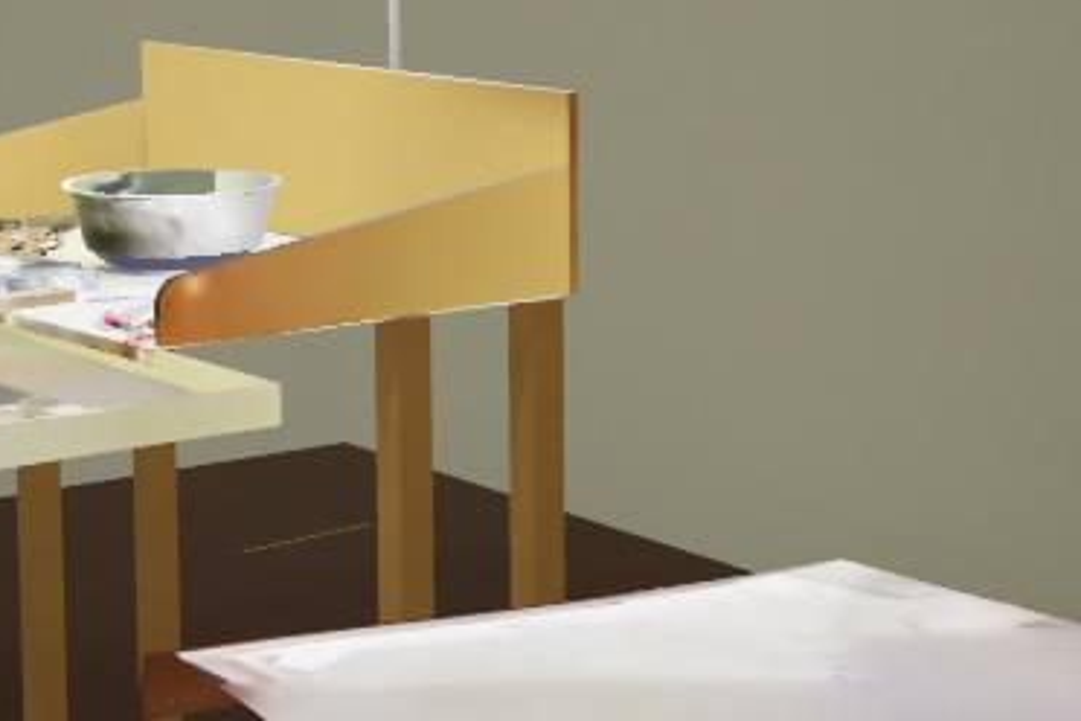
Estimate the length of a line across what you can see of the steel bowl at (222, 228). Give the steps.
True size ~ 20.3 cm
Edge pixels: (75, 219), (266, 219)
Size in pixels = 266 - 75 = 191 px
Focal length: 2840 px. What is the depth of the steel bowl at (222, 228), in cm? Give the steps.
Depth = focal length * true size / size in pixels = 2840 * 20.3 / 191 = 301.8 cm
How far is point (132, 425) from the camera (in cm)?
259.9
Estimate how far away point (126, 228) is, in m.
2.971
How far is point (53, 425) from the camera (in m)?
2.554
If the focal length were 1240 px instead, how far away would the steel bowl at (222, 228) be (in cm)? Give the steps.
Depth = focal length * true size / size in pixels = 1240 * 20.3 / 191 = 131.8 cm
